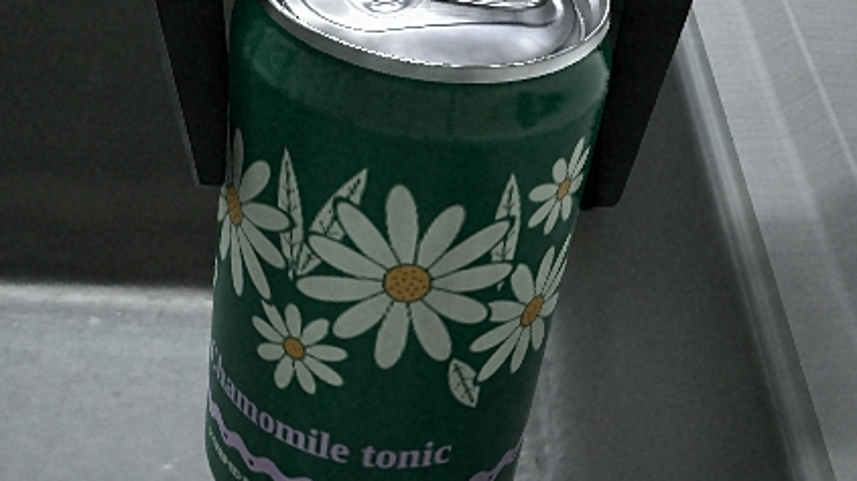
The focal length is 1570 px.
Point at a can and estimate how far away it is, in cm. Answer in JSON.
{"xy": [488, 70], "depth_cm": 21.0}
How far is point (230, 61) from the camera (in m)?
0.231
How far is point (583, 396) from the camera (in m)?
0.432
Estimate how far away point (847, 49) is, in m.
0.366
